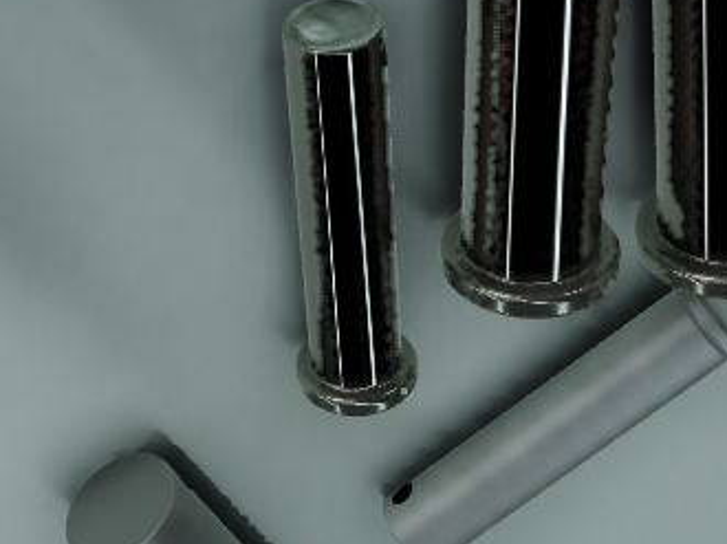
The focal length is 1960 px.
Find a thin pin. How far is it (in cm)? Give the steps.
Location: (571, 434)
Opposite edges: (539, 386), (587, 460)
Size in the image = √((587 - 539)² + (460 - 386)²) = 88 px
Actual size ≈ 1.4 cm
Distance = focal length · actual size / size in the image = 1960 · 1.4 / 88 = 31.2 cm
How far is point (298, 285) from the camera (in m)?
0.29
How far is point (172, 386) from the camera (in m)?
0.30
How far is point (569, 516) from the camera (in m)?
0.34
